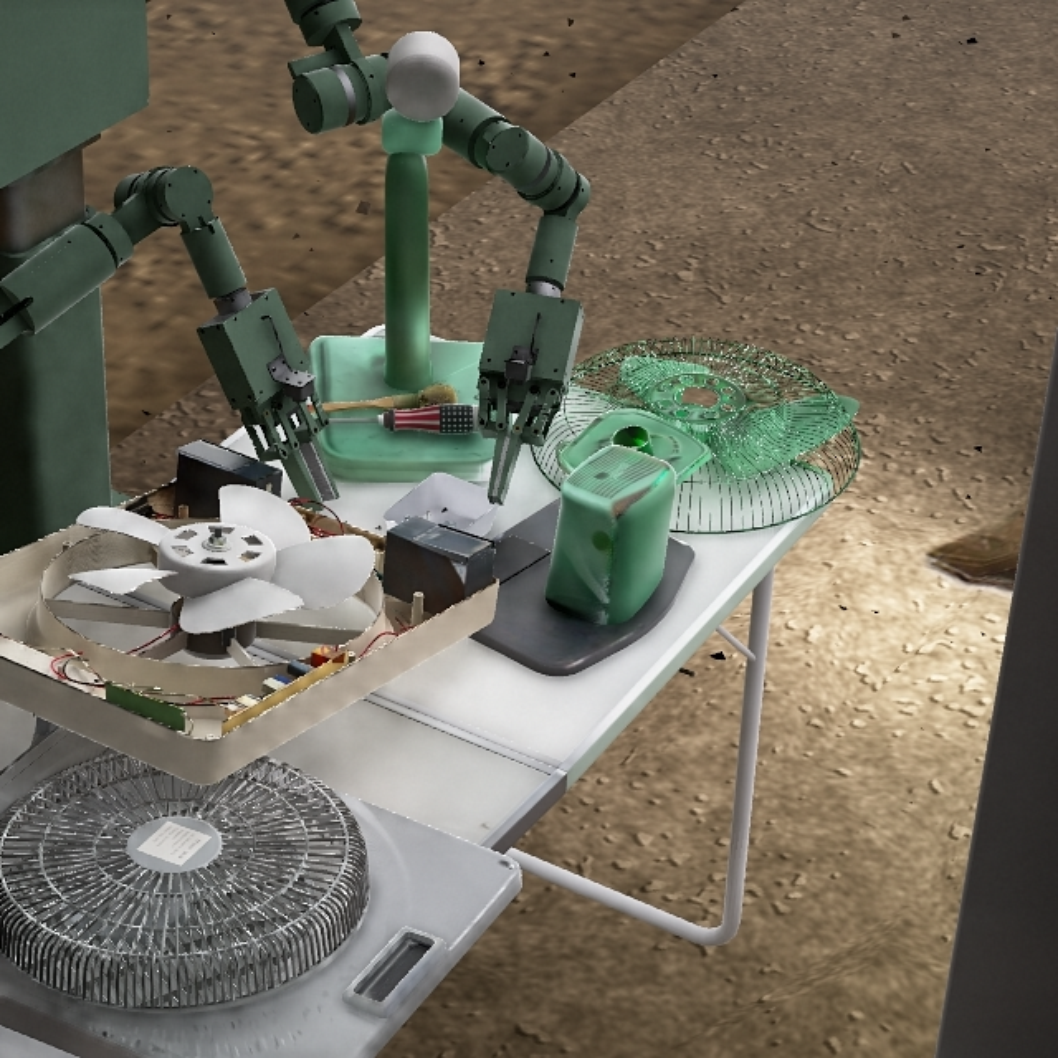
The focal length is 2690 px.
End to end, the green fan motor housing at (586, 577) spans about 0.18 meters.
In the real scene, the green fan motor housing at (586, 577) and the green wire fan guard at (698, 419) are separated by 0.33 meters, point to point.
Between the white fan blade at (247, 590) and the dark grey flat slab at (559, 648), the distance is 0.35 meters.
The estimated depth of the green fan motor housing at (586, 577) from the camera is 2.67 meters.
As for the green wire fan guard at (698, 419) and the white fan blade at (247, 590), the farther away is the green wire fan guard.
